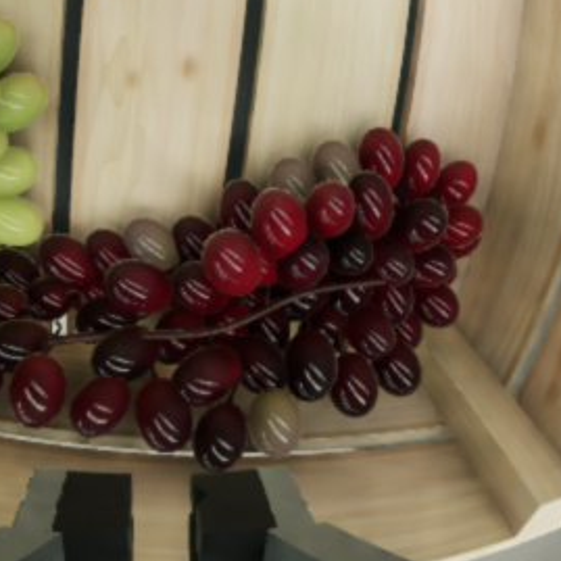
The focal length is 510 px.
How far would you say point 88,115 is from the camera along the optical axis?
0.182m

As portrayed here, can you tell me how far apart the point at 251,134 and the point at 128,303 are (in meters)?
0.084

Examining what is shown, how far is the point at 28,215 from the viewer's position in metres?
0.174

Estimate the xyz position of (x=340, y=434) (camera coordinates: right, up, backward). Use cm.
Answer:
(2.8, -6.7, -21.8)

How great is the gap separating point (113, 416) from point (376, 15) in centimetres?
18.6

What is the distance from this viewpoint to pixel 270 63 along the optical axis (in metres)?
0.189

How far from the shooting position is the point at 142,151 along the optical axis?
0.638 feet

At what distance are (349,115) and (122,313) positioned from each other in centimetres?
12.3

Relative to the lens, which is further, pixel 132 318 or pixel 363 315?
pixel 363 315

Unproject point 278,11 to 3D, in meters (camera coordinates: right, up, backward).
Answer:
(0.003, 0.103, -0.180)

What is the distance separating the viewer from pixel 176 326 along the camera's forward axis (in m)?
0.193

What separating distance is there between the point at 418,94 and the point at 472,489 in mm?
169

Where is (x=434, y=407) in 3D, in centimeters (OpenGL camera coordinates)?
(7.7, -6.5, -24.3)

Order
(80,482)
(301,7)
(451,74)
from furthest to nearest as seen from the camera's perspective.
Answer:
(451,74) → (301,7) → (80,482)

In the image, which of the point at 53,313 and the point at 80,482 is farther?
the point at 53,313

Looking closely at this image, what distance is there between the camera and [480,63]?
21.3 cm

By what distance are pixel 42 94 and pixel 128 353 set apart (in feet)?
0.328

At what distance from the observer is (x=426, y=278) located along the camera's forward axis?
0.213m

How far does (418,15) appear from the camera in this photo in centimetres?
20.0

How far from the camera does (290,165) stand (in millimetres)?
195

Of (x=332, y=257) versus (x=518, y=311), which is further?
(x=518, y=311)

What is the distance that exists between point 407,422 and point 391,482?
0.040m

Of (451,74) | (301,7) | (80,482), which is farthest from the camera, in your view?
(451,74)
